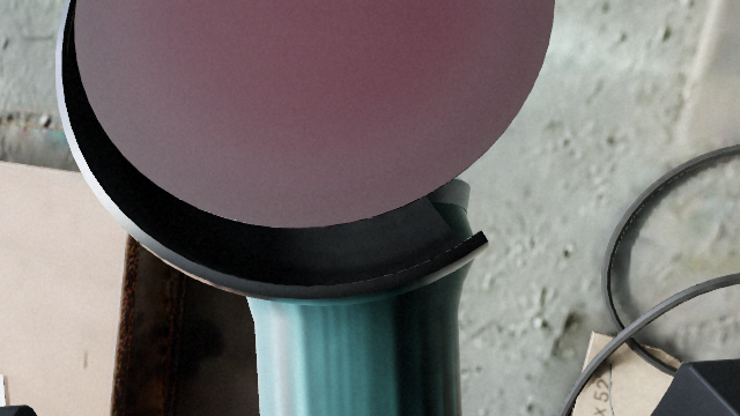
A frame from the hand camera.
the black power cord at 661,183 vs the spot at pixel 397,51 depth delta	17.2 centimeters
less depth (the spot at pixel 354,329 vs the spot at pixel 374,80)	the spot at pixel 374,80
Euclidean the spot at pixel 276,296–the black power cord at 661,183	24.3 centimeters
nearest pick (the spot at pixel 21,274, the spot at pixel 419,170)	the spot at pixel 419,170
